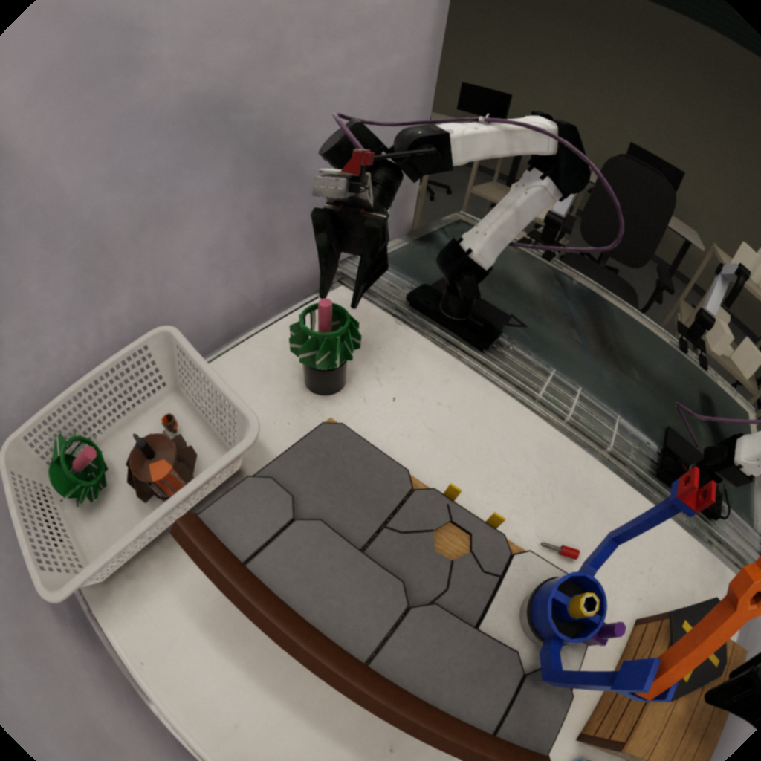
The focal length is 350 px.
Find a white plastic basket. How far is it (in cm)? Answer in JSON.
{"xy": [121, 516], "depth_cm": 36.9}
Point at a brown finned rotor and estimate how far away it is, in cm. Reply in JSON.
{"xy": [153, 450], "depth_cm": 35.9}
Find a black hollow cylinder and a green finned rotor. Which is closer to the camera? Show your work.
Black hollow cylinder: at (334, 381), depth ≈ 52.6 cm
Green finned rotor: at (320, 351), depth ≈ 45.5 cm
Depths: 45.5 < 52.6
Answer: green finned rotor
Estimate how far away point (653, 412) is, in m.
0.60
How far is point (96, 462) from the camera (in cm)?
37.9
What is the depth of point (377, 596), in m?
0.25
